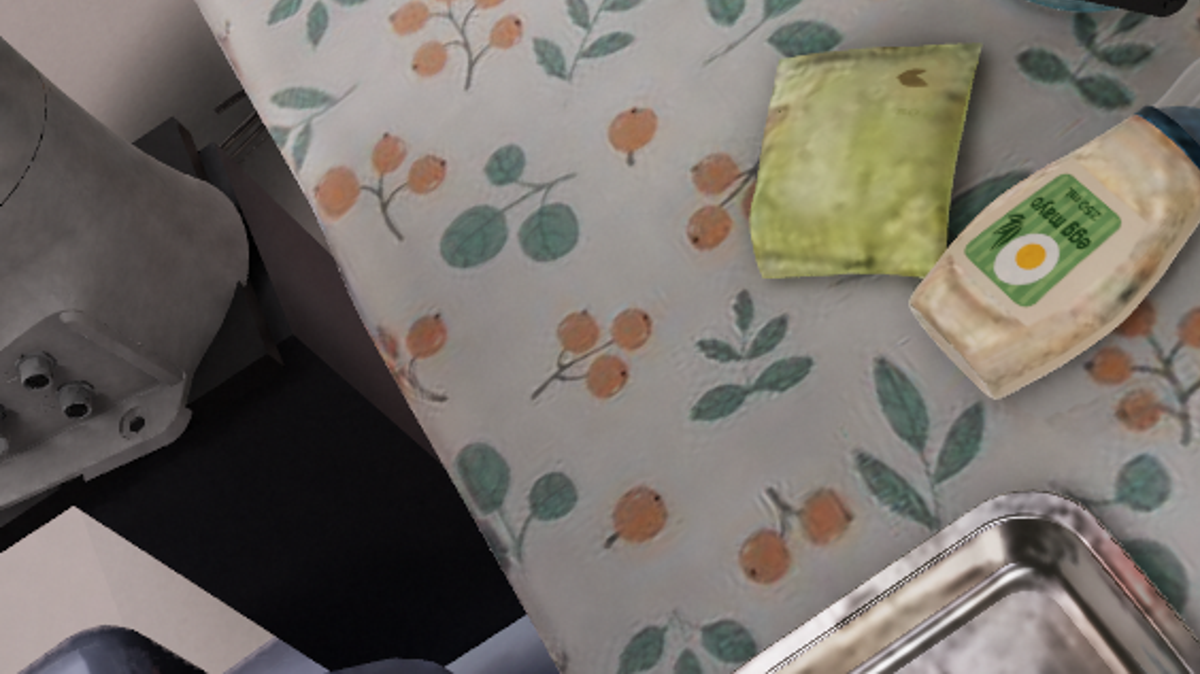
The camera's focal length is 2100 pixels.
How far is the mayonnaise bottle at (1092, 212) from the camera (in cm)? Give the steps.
Real size ≈ 6.5 cm
Edges: (1049, 164), (1155, 282)
Size in the image = √((1155 - 1049)² + (282 - 164)²) = 159 px
Depth = focal length · real size / size in the image = 2100 · 6.5 / 159 = 85.8 cm
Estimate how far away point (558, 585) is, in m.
0.875
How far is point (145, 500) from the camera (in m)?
1.041
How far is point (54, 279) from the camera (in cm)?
92.6
